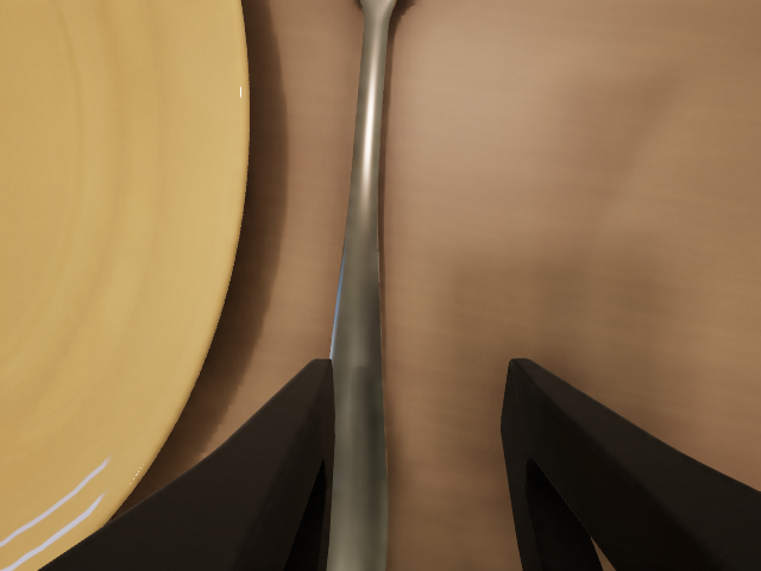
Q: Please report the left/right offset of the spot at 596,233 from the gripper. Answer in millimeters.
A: 35mm to the right
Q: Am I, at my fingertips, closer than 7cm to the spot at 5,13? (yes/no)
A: no
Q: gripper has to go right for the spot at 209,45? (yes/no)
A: no
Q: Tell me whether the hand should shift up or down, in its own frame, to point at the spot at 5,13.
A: up
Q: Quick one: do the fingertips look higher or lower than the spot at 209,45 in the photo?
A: lower
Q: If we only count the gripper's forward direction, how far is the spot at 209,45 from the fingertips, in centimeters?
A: approx. 3cm
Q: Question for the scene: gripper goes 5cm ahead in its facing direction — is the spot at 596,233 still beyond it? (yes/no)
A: no
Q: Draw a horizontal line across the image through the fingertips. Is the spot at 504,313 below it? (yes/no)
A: no
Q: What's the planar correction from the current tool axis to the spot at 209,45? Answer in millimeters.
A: 35mm to the left; 46mm up
